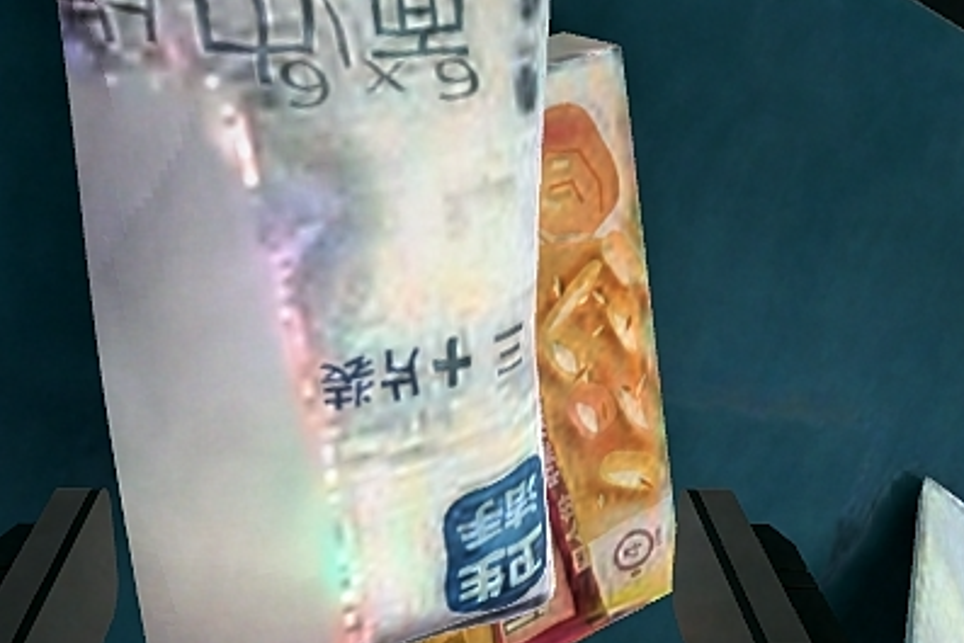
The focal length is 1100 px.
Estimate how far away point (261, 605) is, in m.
0.204
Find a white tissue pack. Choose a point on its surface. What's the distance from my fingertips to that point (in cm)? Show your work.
Where the fingertips would meet: at (394, 519), depth ≈ 17.2 cm
White tissue pack: at (346, 71), depth ≈ 18.5 cm
Forward = object depth − fingertip depth = 18.5 − 17.2 = 1.3 cm
Right of the fingertips ≈ -0.8 cm
Down from the fingertips ≈ -7.2 cm
Distance = √(forward² + right² + down²) = √(1.3² + (-0.8)² + (-7.2)²) = 7.4 cm
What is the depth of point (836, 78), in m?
0.300
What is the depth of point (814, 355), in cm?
32.7
